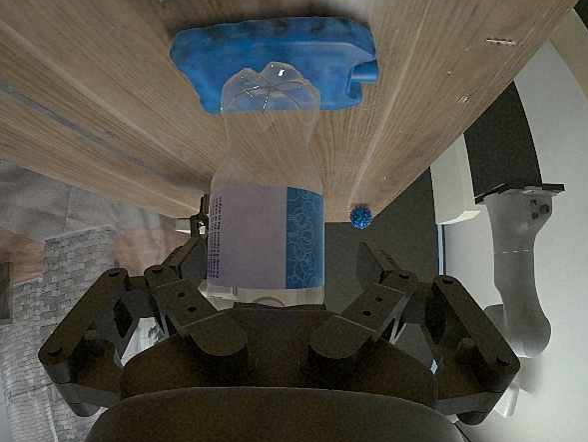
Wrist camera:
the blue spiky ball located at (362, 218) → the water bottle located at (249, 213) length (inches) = 24
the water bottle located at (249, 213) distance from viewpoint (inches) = 5
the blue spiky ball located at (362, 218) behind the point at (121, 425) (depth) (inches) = 27
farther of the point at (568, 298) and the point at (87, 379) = point at (568, 298)
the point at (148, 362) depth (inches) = 2
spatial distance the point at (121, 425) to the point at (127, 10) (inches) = 8
